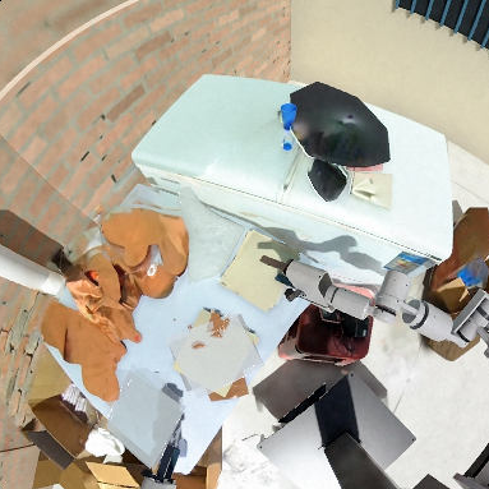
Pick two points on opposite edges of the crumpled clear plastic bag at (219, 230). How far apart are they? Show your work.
Real size ≈ 18.1 cm
Edge pixels: (188, 234), (244, 227)
Size in the image = sqrt((244 - 188)^2 + (234 - 227)^2) = 56 px
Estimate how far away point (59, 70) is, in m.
0.474
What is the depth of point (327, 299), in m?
0.532
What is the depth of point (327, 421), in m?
0.880
